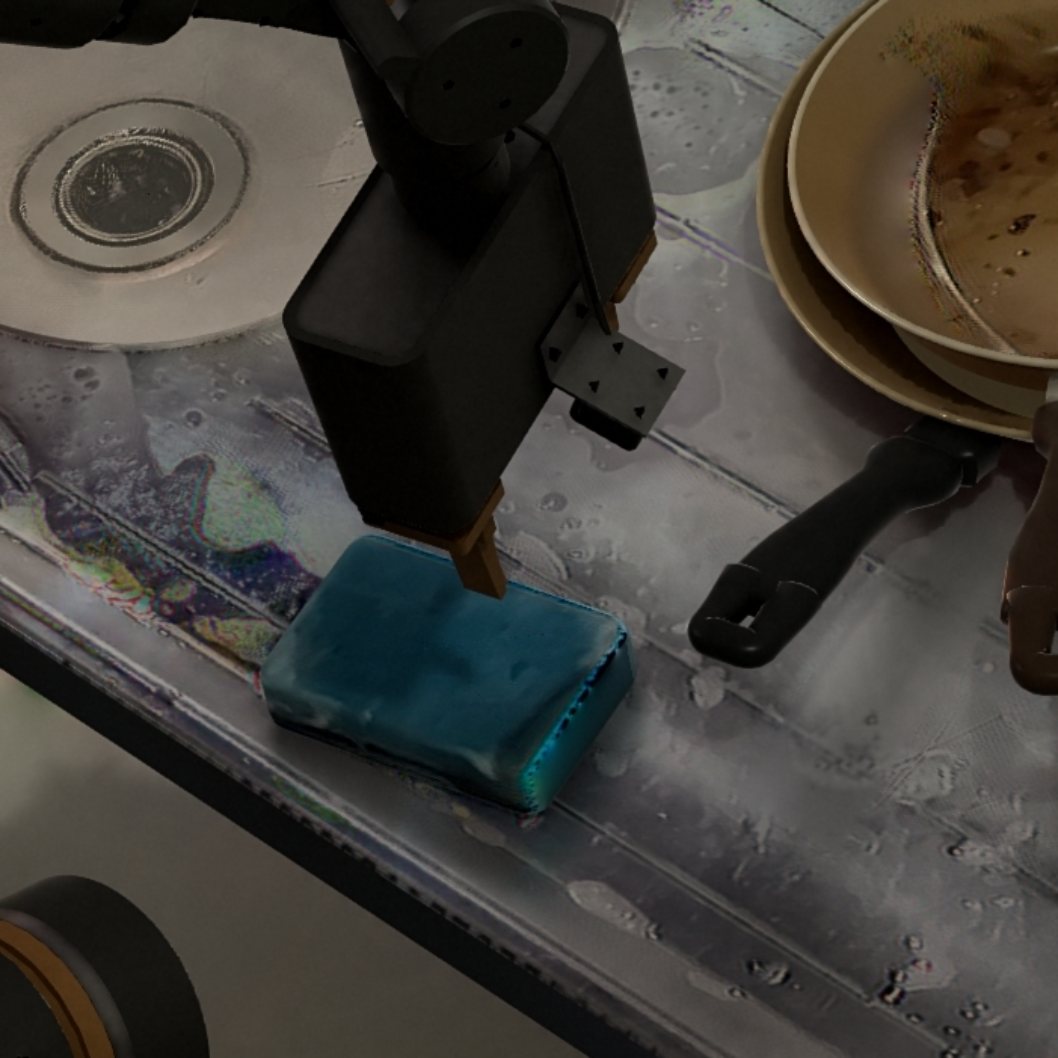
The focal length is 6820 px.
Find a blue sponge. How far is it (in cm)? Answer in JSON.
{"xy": [506, 684], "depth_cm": 223.4}
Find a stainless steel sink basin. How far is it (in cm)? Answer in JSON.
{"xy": [95, 346], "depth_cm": 239.8}
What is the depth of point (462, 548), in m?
2.10
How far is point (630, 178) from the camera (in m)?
2.11
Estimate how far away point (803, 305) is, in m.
2.32
